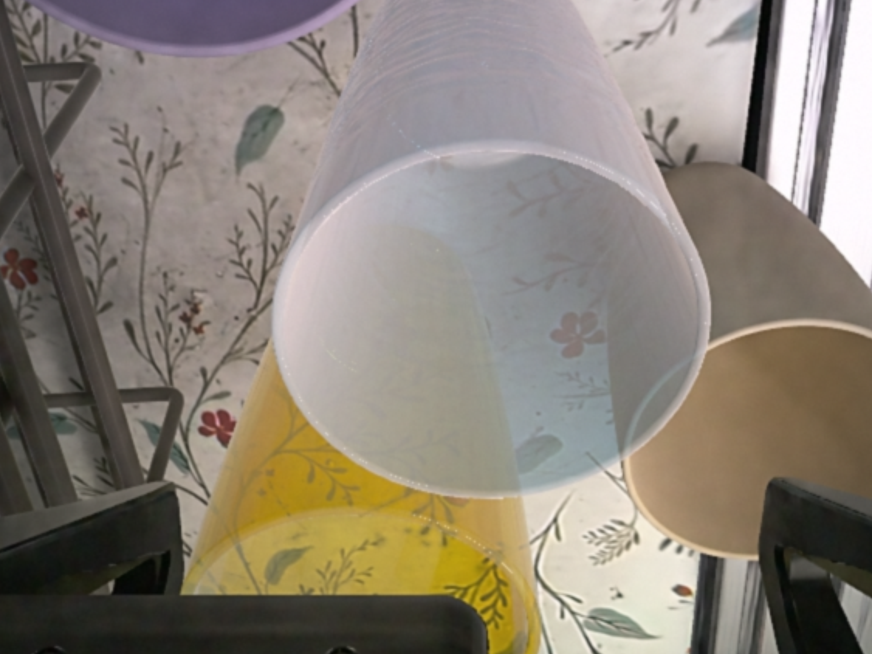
How wide is the translucent cup at (488, 148), for grasping purposes?
A) 8 mm
B) 37 mm
C) 17 mm
D) 79 mm
Answer: D
length the translucent cup at (488, 148) please
A) 115 mm
B) 58 mm
Answer: A
Work out how far the translucent cup at (488, 148) is from the camera's viewpoint.
A) 58 mm
B) 350 mm
C) 106 mm
D) 193 mm
Answer: D
